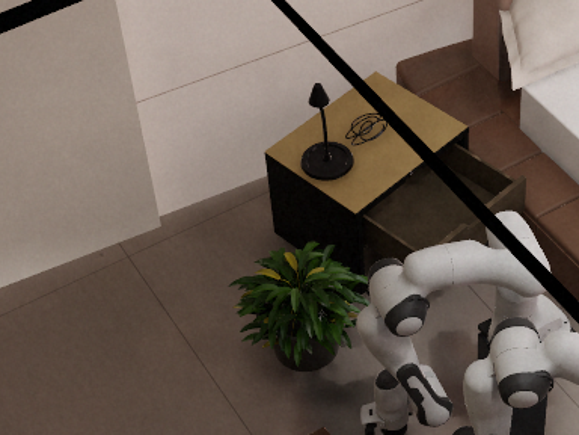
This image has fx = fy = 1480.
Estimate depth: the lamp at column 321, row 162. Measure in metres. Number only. 4.52
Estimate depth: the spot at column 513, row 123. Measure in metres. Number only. 4.82
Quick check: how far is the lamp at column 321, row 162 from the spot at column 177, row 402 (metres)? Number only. 0.85
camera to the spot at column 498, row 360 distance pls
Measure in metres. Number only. 3.32
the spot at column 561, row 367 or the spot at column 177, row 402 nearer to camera spot at column 561, row 367
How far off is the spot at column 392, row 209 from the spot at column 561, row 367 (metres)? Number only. 1.40
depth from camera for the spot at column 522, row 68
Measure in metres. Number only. 4.67
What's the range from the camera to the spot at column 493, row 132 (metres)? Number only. 4.79
